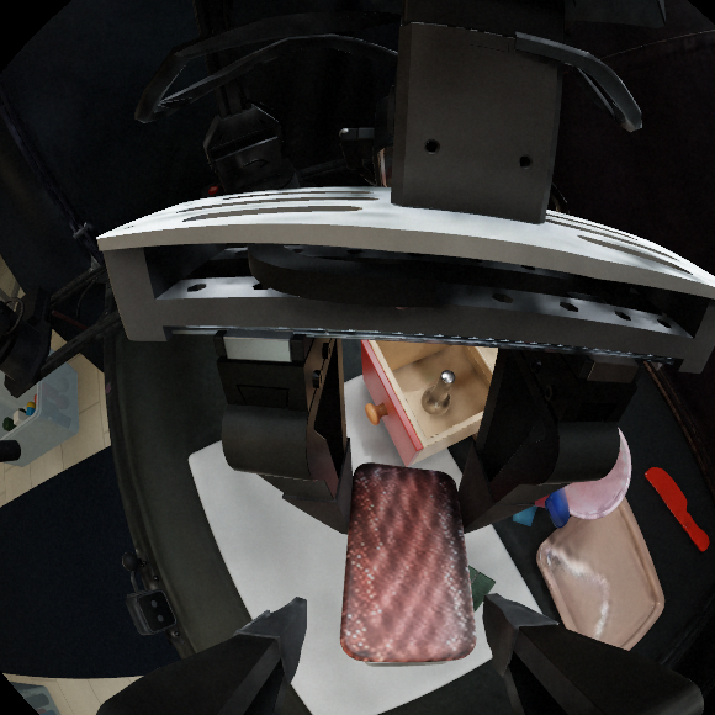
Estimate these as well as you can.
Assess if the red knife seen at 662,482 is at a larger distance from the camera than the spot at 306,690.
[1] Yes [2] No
1

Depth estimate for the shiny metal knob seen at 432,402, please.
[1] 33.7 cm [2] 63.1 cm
1

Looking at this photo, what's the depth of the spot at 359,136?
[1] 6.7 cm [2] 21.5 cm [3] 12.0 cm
3

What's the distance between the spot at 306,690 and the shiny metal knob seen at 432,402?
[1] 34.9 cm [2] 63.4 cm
1

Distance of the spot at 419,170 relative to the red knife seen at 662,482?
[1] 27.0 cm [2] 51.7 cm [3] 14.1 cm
2

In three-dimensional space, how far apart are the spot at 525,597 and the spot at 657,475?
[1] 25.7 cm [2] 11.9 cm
1

